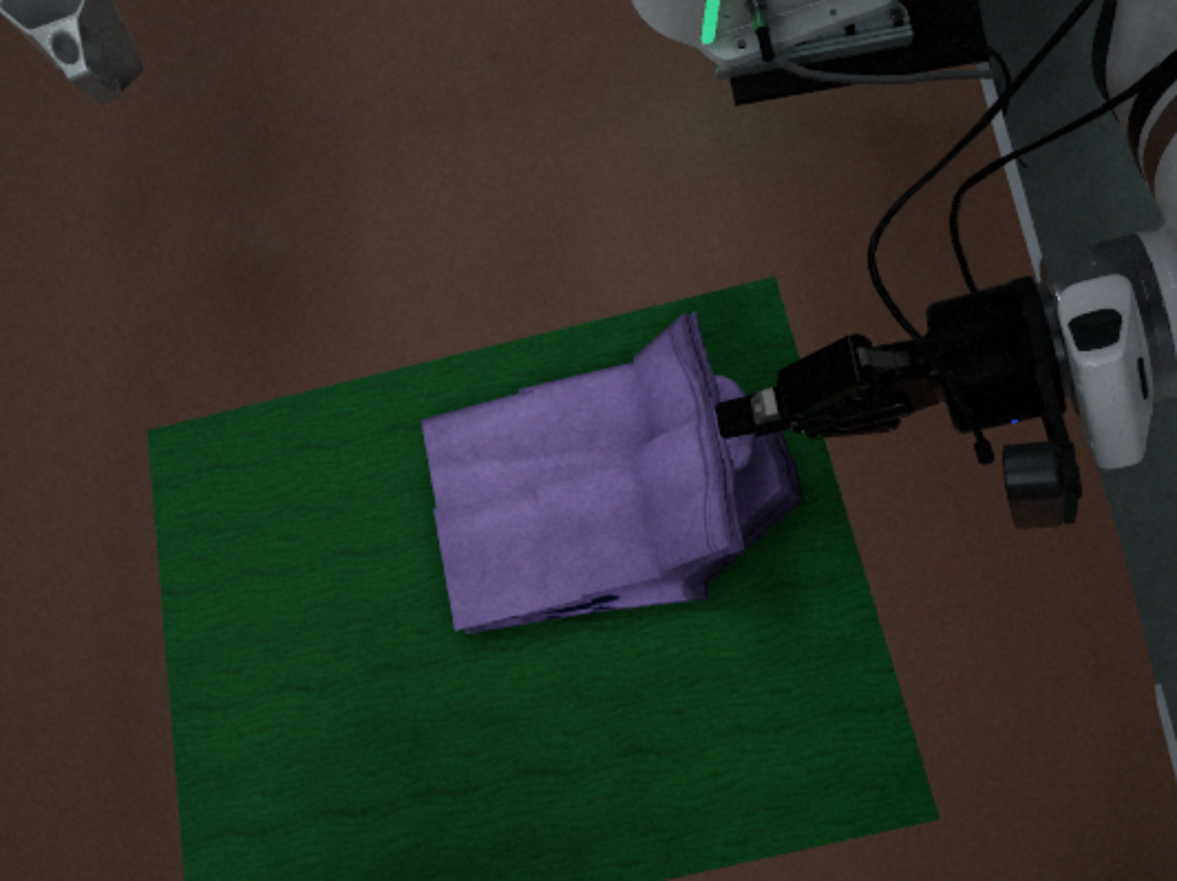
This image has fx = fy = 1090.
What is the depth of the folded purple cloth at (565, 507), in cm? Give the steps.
Physical size ≈ 21.1 cm
Edge pixels: (441, 558), (747, 434)
Size in pixels = √((747 − 441)² + (558 − 434)²) = 330 px
Depth = focal length × physical size ÷ size in pixels = 1090 × 21.1 ÷ 330 = 69.7 cm
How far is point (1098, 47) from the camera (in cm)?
56.0
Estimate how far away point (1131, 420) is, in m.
0.510
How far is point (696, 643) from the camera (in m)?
0.679
